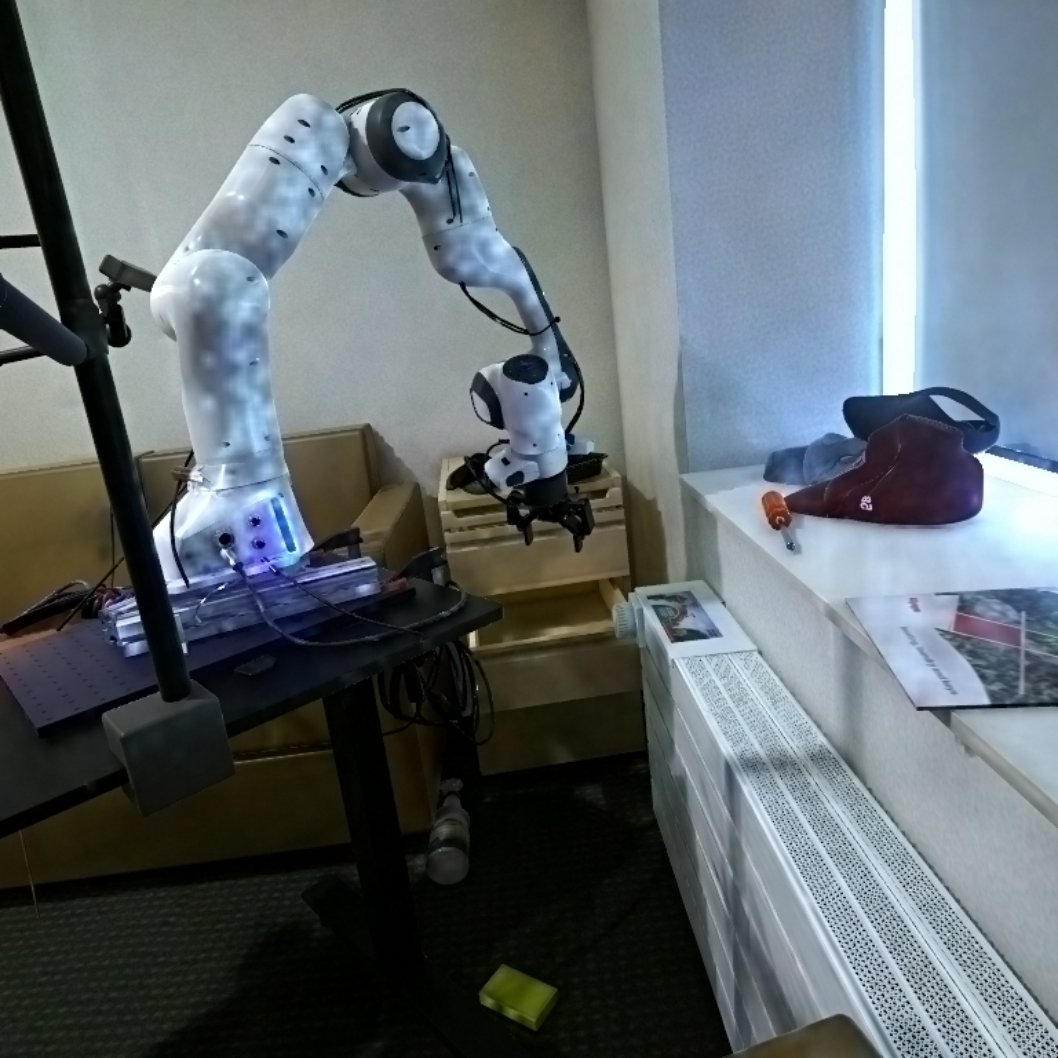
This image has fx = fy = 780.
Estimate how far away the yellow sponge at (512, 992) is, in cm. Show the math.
Real size ≈ 11.7 cm
Edge pixels: (488, 980), (550, 1012)
Apparent size = sqrt((550 - 488)^2 + (1012 - 980)^2) = 70 px
Distance = focal length * real size / apparent size = 780 * 11.7 / 70 = 130.4 cm
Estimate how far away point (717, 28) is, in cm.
123.3
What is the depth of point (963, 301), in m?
1.199
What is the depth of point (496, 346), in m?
2.112
